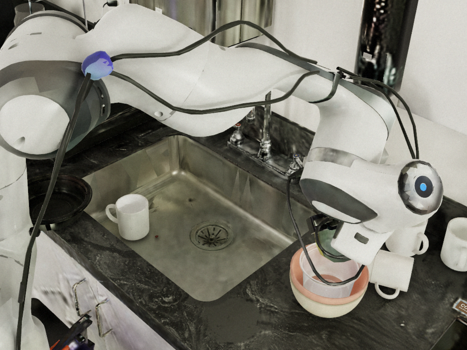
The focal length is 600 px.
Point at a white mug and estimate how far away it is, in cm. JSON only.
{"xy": [131, 221], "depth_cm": 146.3}
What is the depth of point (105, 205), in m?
1.577
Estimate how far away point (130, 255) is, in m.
1.256
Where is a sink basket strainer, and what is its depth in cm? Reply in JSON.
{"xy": [210, 239], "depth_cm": 154.6}
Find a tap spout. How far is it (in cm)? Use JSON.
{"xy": [267, 109], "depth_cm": 147.7}
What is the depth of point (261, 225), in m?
1.560
